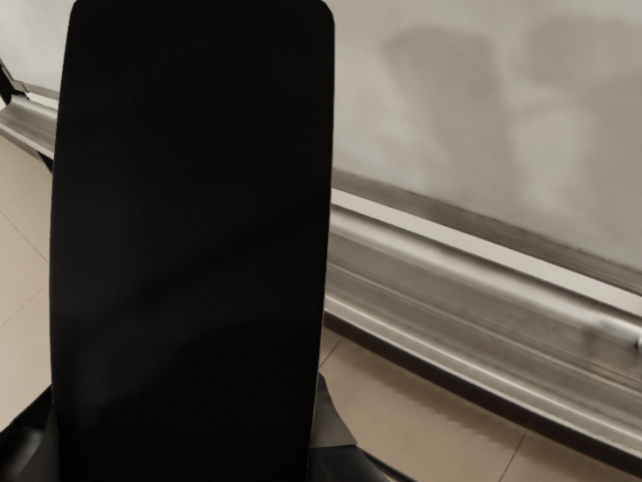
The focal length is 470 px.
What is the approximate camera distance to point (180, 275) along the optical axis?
7.6 centimetres

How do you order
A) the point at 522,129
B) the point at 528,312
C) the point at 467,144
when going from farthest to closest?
the point at 528,312 > the point at 467,144 > the point at 522,129

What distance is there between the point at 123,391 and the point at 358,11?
19.2 centimetres

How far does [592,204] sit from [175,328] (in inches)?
8.04

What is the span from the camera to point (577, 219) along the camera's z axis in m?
0.215

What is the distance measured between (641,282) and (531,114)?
11.3 centimetres

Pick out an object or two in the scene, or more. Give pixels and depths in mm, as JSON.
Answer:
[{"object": "eraser", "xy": [177, 125], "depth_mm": 73}]

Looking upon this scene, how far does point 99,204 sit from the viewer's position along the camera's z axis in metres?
0.072

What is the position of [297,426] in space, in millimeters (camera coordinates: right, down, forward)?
(-3, 34, 82)

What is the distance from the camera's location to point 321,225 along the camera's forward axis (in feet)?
0.261

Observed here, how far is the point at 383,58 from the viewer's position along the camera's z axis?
215mm

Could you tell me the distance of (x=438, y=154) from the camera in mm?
244

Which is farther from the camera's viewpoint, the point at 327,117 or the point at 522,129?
the point at 522,129

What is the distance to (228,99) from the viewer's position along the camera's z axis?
7.5 cm

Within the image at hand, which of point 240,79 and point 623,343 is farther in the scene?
point 623,343

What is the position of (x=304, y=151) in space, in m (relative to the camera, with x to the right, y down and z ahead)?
(-0.003, -0.015, 0.078)

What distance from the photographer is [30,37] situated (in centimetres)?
46.0
